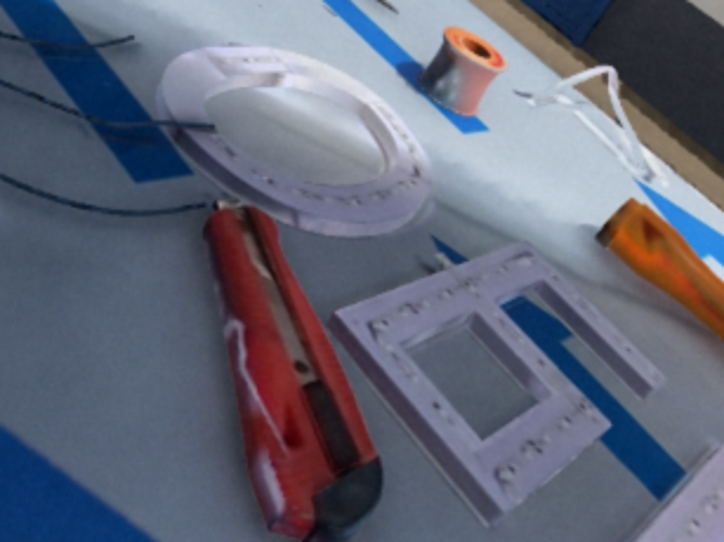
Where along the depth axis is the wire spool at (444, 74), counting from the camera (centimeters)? about 52.4 cm
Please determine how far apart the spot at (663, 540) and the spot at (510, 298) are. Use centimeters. about 12.3 cm
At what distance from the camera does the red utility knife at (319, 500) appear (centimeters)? about 25.8 cm
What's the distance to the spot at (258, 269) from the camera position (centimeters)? about 31.9 cm
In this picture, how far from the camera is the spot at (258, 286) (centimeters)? about 31.3 cm
